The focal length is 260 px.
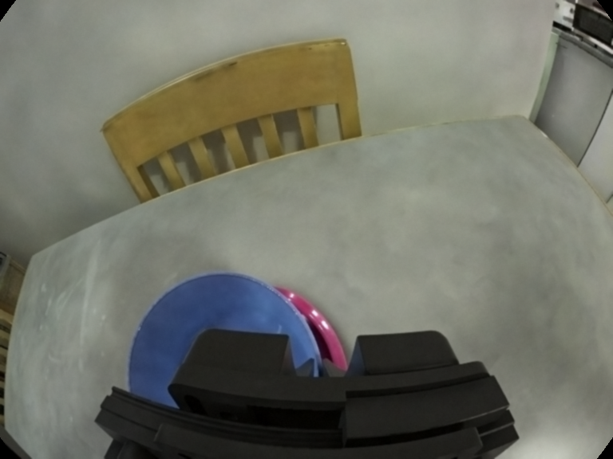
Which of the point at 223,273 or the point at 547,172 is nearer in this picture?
the point at 223,273

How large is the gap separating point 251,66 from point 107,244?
363 millimetres

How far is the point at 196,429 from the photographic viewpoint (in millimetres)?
31

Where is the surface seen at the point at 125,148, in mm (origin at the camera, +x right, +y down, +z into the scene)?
(-304, -136, 339)

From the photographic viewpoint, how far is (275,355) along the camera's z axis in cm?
4.3

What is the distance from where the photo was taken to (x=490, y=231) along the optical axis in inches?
9.22

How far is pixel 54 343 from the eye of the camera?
23.7 cm

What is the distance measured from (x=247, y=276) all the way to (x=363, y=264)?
0.122m

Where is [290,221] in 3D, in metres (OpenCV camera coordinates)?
(-0.019, -0.009, 0.290)

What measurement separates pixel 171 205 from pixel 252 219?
0.150 m

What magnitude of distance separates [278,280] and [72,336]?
1.110 ft

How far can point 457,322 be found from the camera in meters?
0.191

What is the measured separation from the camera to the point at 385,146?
34.1 centimetres

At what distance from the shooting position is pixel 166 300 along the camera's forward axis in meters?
0.173

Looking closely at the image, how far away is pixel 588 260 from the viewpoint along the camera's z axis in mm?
176

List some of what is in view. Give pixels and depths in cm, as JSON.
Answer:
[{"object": "wooden chair", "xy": [190, 108], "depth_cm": 34.0}]

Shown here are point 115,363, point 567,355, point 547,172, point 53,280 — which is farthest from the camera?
point 53,280

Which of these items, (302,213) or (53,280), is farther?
(53,280)
